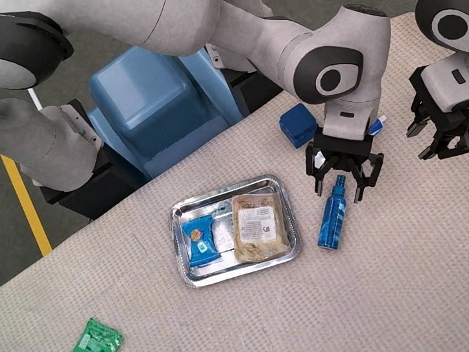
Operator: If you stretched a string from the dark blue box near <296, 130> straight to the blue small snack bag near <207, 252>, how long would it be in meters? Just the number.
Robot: 0.314
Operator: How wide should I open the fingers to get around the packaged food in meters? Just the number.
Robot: 0.103
